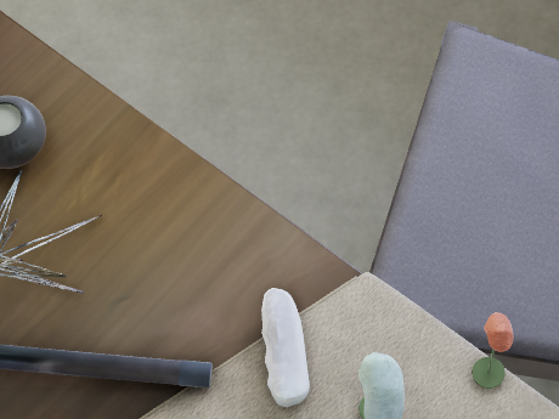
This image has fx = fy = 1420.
From this vantage point, how far off is the long black pole at 55,361?
~1.4 metres
From where this photo was taken, how far away is the spot at pixel 41,171?
~1.5 metres
Of the spot at pixel 73,183 and the spot at pixel 400,192, is the latter farther from the camera?
yes
